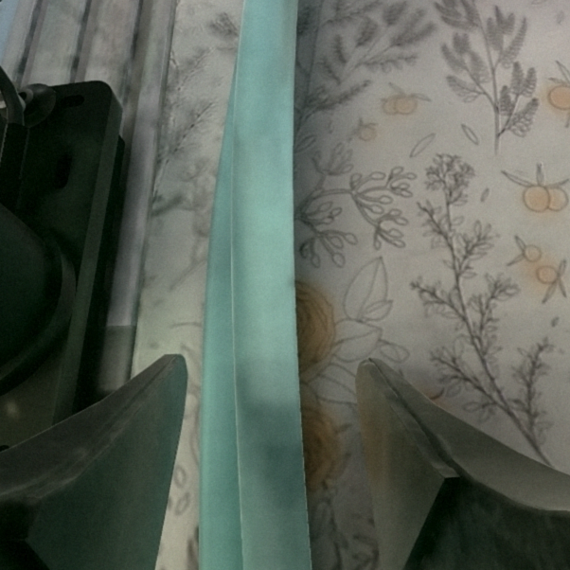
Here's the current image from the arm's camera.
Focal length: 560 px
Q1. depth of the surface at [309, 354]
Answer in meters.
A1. Roughly 0.194 m.

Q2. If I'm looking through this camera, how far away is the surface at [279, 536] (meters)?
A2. Roughly 0.146 m.

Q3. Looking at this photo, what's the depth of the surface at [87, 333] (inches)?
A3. Roughly 8.3 in.

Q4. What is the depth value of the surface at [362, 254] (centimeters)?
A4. Roughly 20.7 cm.

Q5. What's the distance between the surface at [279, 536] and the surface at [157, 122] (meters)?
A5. Roughly 0.183 m.

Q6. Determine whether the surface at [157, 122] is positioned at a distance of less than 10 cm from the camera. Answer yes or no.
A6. No.

